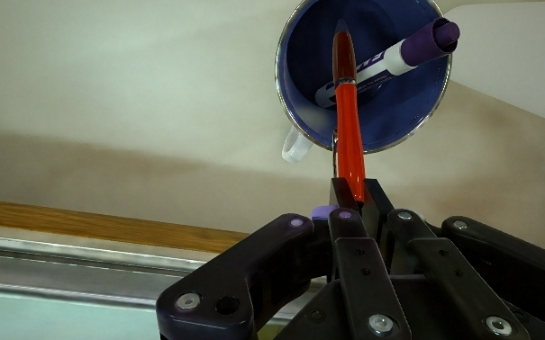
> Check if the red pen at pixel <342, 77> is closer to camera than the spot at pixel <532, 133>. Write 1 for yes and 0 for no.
1
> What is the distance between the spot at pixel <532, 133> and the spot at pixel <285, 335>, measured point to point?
approx. 314 mm
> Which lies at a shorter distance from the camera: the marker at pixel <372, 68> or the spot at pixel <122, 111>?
the marker at pixel <372, 68>
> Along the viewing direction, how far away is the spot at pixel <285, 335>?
approx. 78 mm
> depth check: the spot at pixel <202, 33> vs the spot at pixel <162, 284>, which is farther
the spot at pixel <202, 33>
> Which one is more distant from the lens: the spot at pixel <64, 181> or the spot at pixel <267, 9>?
the spot at pixel <64, 181>
